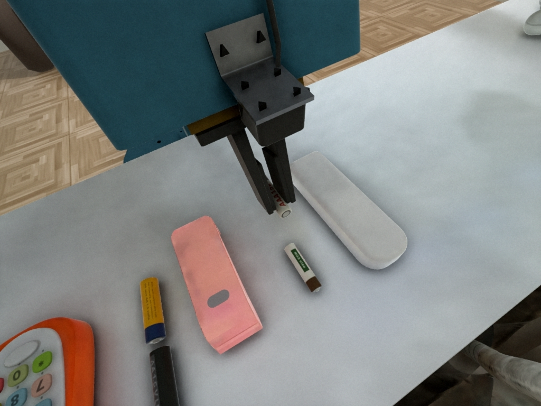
(1) depth of the yellow battery at (156, 331)
(in centimetres)
Solution: 17.5
(2) Please report the distance between the lens and the white remote control at (327, 193). (in centimetres)
Solution: 21.9
(3) Along the viewing direction, how far away is the small white battery at (314, 283) (centimetres)?
Solution: 18.5
(4) What's the depth of the surface at (11, 205) in this frame (centimetres)?
Solution: 105.3
(5) Which is closer to where the photo was taken from, the black battery at (165, 394) or the surface at (215, 11)?
Solution: surface at (215, 11)
